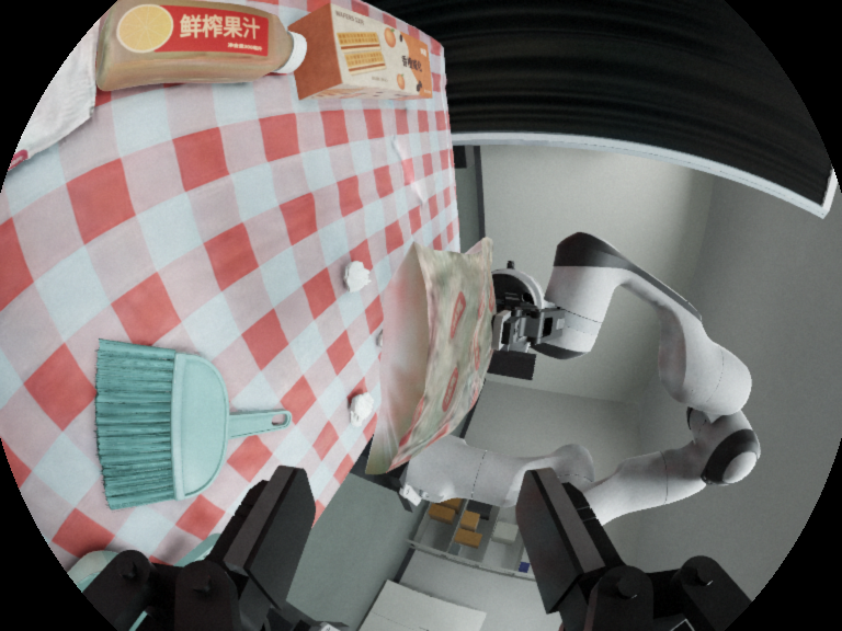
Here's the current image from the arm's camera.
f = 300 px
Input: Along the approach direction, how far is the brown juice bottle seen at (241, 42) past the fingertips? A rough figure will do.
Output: 3 in.
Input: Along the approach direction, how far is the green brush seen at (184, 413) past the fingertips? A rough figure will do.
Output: 3 in.
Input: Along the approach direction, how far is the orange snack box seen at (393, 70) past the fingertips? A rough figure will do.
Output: 10 in.
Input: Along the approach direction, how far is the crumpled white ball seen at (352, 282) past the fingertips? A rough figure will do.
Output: 11 in.
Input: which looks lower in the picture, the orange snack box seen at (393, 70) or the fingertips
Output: The fingertips.
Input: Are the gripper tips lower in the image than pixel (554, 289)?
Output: Yes.
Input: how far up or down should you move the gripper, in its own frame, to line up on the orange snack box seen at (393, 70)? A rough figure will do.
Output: Up by 11 in.
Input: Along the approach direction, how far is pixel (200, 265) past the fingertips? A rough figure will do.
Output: 5 in.
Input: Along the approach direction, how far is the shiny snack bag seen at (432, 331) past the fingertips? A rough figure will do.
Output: 1 in.
